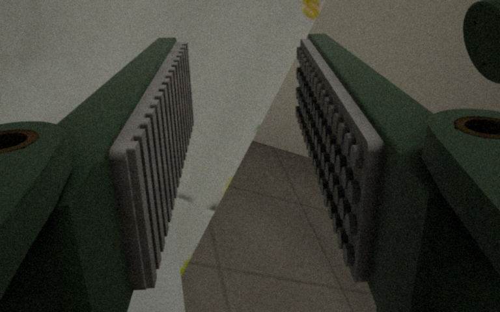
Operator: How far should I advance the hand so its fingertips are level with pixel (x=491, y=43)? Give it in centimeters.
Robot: 35.2 centimeters or so.
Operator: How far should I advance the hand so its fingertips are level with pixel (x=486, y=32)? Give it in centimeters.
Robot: 35.8 centimeters or so.
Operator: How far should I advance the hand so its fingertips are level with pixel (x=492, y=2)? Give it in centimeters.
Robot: 34.9 centimeters or so.
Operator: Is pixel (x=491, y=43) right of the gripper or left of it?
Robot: Easy: right.
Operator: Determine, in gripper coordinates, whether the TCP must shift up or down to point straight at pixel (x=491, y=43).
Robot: For pointing at pixel (x=491, y=43), the required vertical shift in the gripper frame is down.
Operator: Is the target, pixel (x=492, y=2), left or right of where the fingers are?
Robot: Pretty sure it's right.
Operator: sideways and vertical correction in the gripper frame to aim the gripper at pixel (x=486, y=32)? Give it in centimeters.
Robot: The sideways and vertical offset from the gripper's axis to pixel (x=486, y=32) is 25.0 centimeters right and 5.0 centimeters down.
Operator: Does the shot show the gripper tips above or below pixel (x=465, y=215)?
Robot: The gripper tips appear above pixel (x=465, y=215) in the shot.
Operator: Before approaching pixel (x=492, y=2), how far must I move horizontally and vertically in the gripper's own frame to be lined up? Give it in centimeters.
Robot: The gripper should go 24.5 centimeters right and 2.1 centimeters down.
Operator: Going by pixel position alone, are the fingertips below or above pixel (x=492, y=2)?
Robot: The fingertips appear below pixel (x=492, y=2) in the image.
